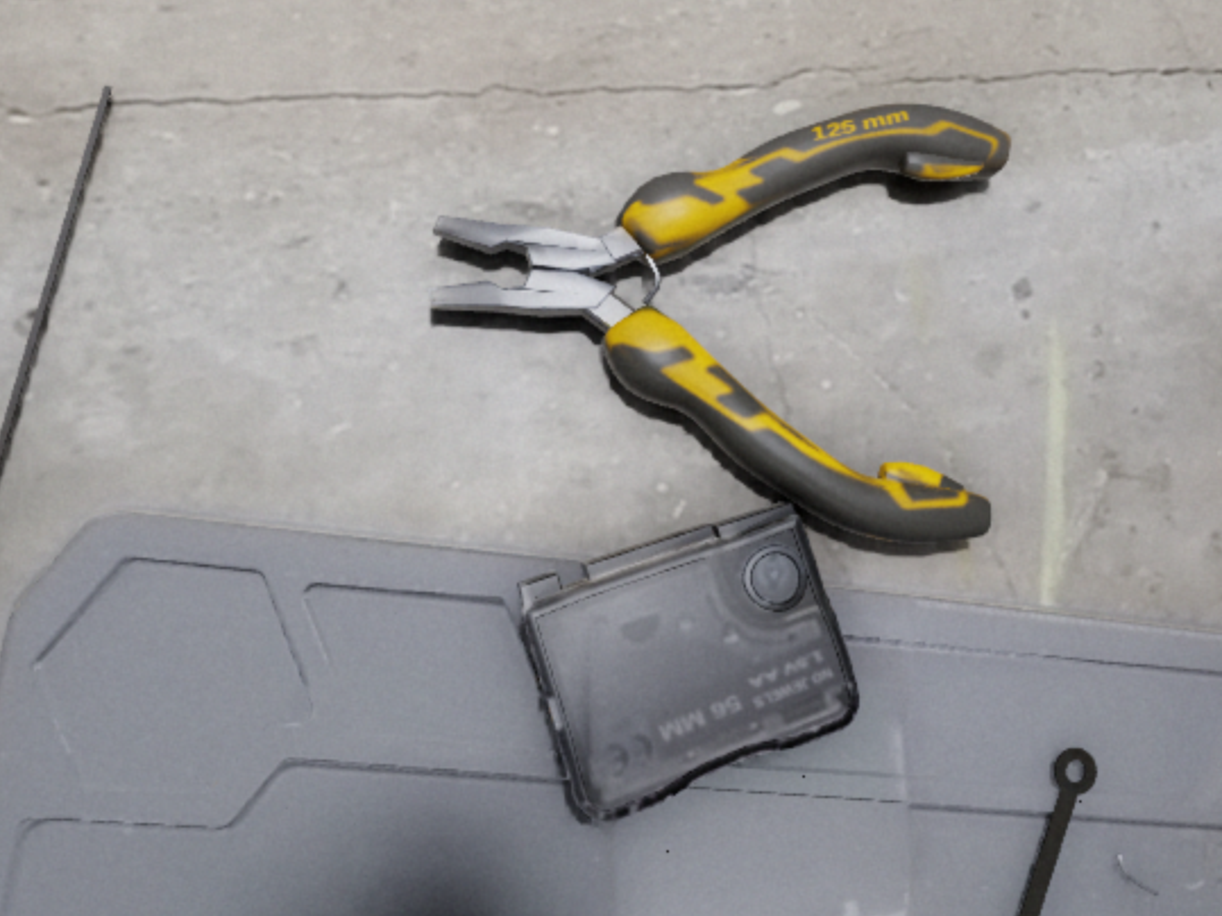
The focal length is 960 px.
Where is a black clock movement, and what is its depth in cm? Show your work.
Position in the image: (667, 708)
Opposite edges: (548, 706), (836, 616)
Apparent size = √((836 - 548)² + (706 - 616)²) = 302 px
True size ≈ 5.8 cm
Distance = focal length × true size / apparent size = 960 × 5.8 / 302 = 18.4 cm
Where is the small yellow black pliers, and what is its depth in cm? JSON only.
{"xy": [765, 182], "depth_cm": 20.0}
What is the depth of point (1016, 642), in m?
0.213
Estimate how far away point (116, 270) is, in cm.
19.2
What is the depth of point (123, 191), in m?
0.194
